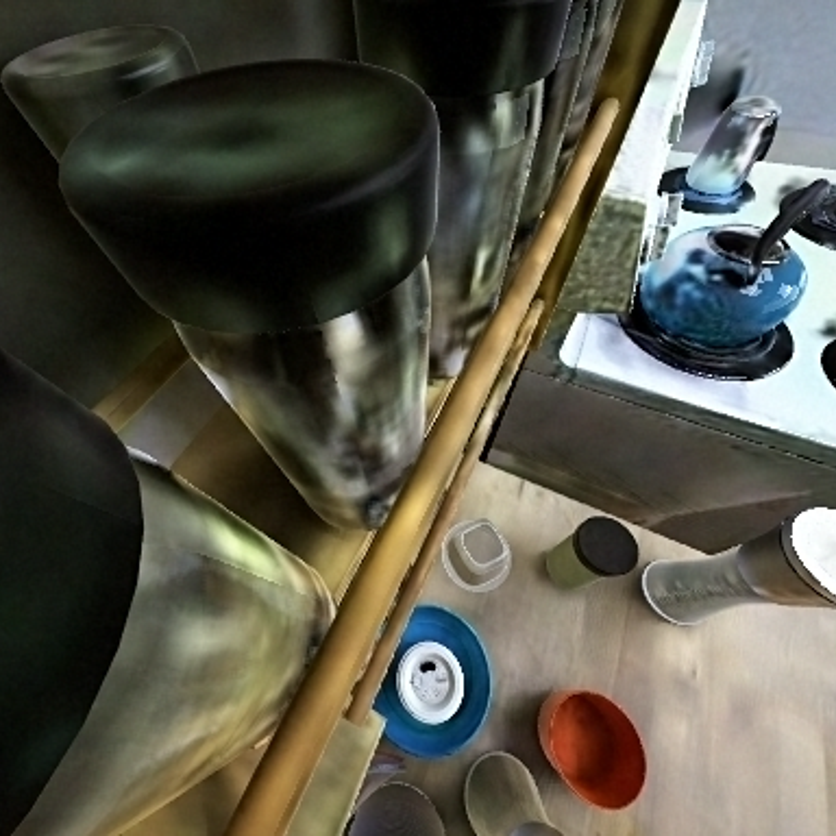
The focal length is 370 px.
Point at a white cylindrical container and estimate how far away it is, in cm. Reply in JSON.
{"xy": [427, 682], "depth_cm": 27.5}
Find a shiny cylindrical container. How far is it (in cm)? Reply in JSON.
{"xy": [739, 138], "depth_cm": 67.9}
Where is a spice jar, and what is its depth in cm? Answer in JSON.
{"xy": [294, 294], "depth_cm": 3.7}
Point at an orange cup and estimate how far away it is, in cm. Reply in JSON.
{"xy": [604, 745], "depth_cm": 32.9}
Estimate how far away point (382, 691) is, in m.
0.356
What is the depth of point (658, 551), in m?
0.413
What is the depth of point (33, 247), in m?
0.081
